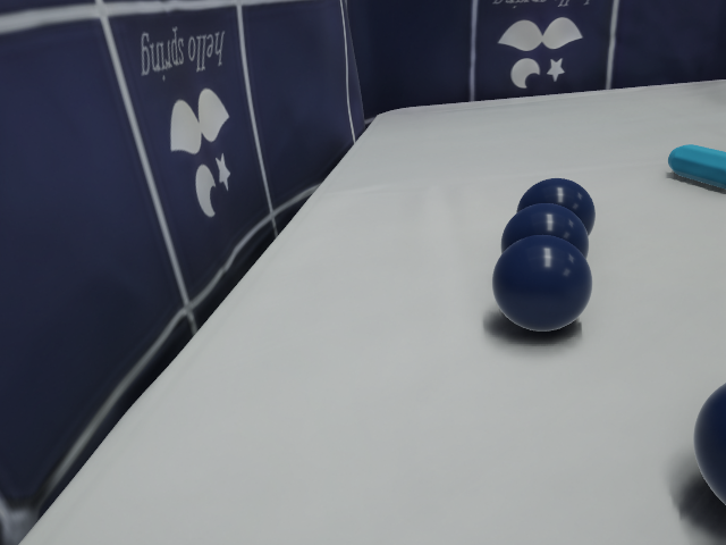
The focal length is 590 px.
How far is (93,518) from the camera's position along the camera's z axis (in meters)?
0.16

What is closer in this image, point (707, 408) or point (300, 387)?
point (707, 408)

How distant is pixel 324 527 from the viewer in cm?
14.6

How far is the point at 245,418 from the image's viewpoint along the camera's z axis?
19.0cm

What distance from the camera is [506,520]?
0.14 m

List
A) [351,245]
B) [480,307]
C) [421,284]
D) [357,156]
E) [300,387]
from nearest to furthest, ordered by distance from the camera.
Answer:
[300,387], [480,307], [421,284], [351,245], [357,156]

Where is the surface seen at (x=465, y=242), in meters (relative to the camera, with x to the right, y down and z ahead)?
(0.053, -0.015, 0.301)

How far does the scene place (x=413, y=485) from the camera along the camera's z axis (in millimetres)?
155

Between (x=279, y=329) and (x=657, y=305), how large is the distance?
0.15 metres

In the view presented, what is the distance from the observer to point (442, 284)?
0.855ft

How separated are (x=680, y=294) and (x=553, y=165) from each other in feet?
0.65

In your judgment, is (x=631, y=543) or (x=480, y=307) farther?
(x=480, y=307)

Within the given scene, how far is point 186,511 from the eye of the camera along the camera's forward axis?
0.16 metres

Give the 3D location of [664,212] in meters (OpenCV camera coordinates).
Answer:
(0.157, -0.031, 0.306)

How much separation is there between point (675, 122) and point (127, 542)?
19.49 inches

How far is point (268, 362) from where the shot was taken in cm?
21.8

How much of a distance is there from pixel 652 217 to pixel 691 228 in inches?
0.87
